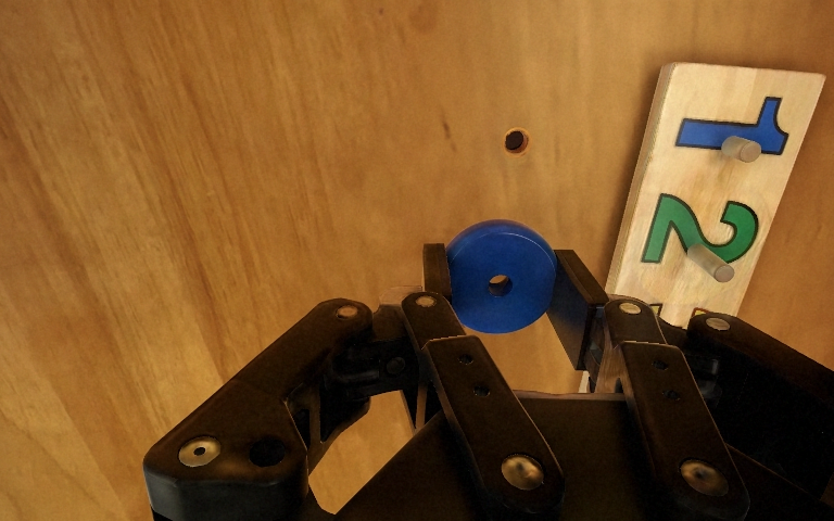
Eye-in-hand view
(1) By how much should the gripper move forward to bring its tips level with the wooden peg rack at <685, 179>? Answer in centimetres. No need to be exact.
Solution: 3 centimetres
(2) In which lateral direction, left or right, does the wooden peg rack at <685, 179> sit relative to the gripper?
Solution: Right
